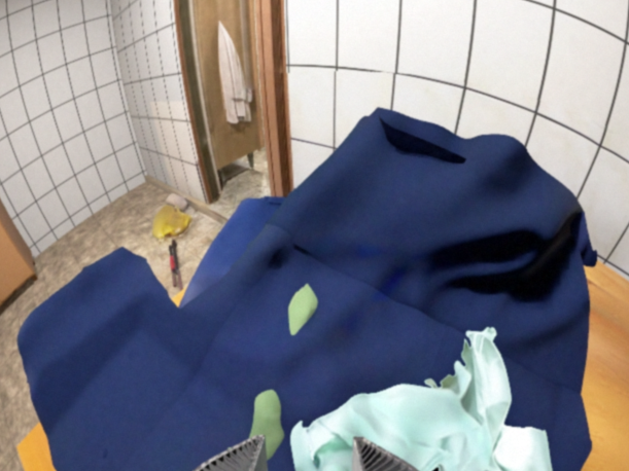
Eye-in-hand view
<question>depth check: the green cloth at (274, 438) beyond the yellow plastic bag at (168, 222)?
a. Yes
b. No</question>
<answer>b. No</answer>
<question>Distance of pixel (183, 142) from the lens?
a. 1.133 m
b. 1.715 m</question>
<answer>b. 1.715 m</answer>
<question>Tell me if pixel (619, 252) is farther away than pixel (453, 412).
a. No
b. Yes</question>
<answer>b. Yes</answer>
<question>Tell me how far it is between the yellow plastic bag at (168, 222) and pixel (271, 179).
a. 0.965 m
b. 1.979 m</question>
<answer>a. 0.965 m</answer>
